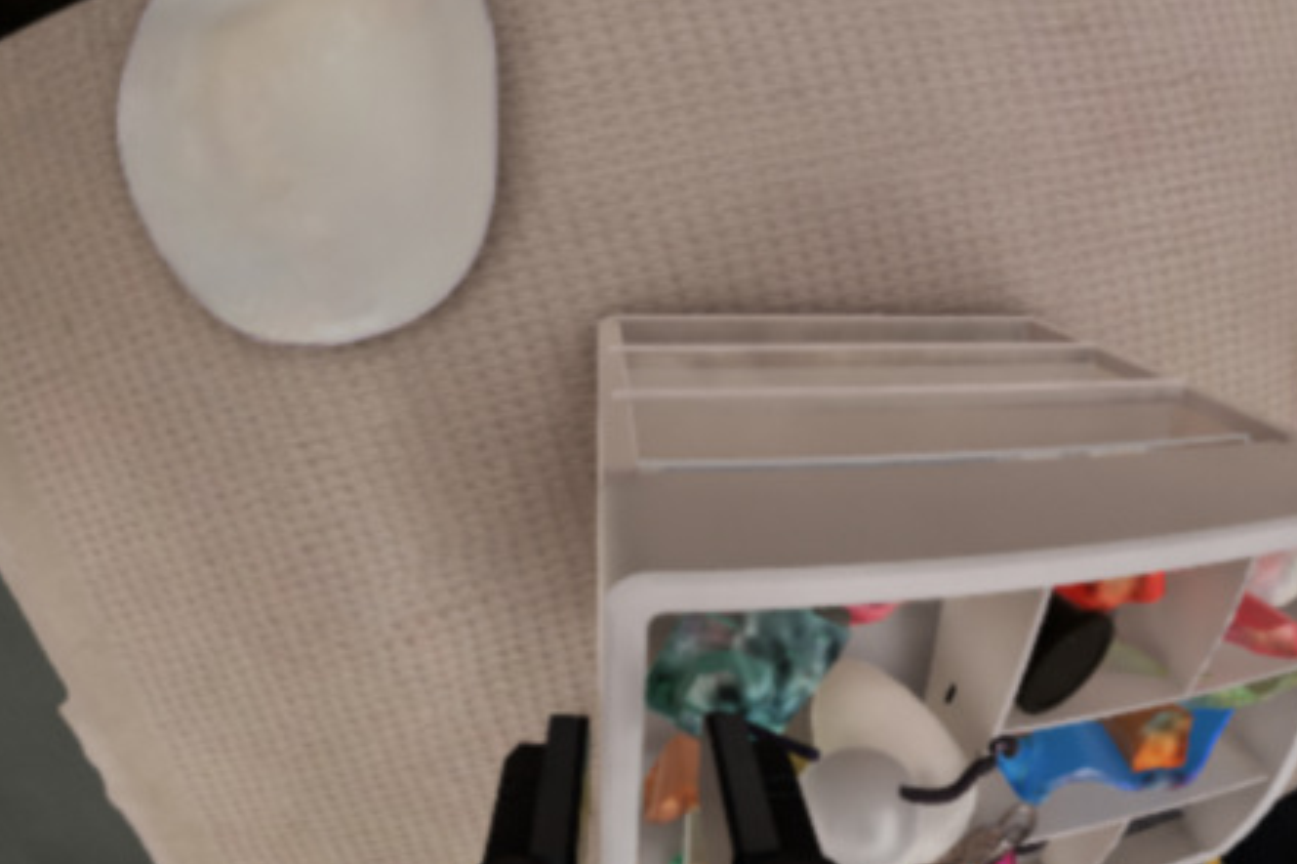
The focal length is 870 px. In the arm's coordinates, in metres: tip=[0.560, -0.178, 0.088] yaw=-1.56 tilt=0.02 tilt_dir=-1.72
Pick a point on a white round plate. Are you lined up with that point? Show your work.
White round plate: at (335, 221)
Where the gripper would land: (640, 708)
Gap right in the picture ~ -0.123 m
Gap up in the picture ~ 0.076 m
Picture right, in the arm's axes = (cos(yaw), sin(yaw)) = (cos(-1.56), sin(-1.56)) = (0.011, -1.000)
Picture up, in the arm's axes = (-sin(yaw), cos(yaw)) = (1.000, 0.011)
Move = gap right * picture right + gap up * picture up = -0.123 * (0.011, -1.000) + 0.076 * (1.000, 0.011) = (0.075, 0.124) m
Goal = tip + move = (0.560, -0.178) + (0.075, 0.124) = (0.635, -0.054) m
Length of the move = sqrt(0.075**2 + 0.124**2) = 0.145 m
Lined up (within 0.02 m)? 0.145 >= 0.02, so no
